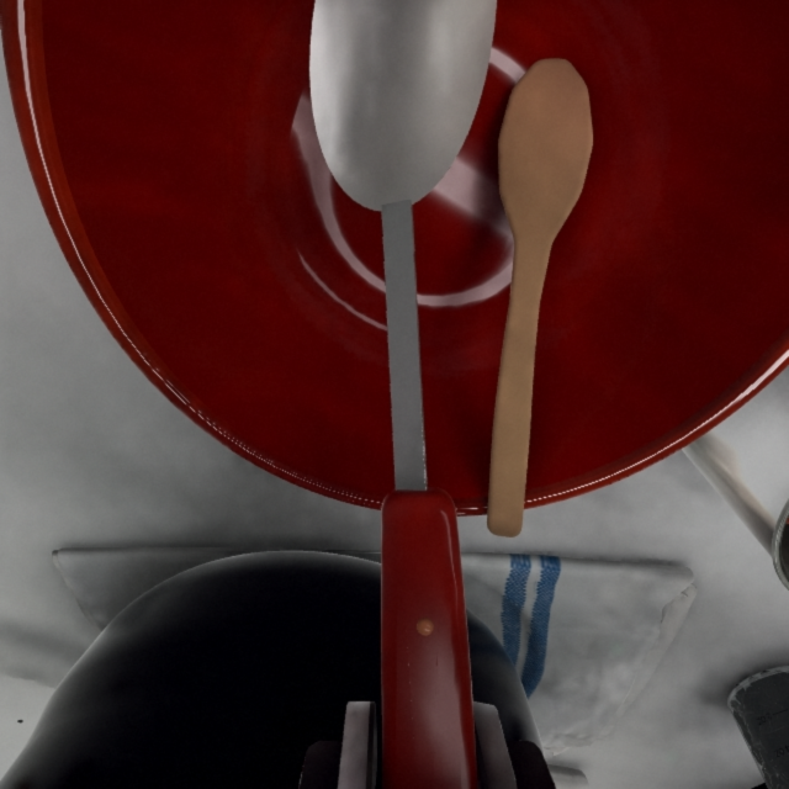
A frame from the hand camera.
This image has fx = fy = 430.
What two moves in the plane at right angles to the fingers would put the TCP in line with the small wooden spoon at (551, 141)? I need it in centimetres. Digits only. Count right and up as positive.
=> [3.5, 13.0]
how far do I still have to push forward to be even with the small wooden spoon at (551, 141)
I need it in centimetres. Digits only.
=> 4.6
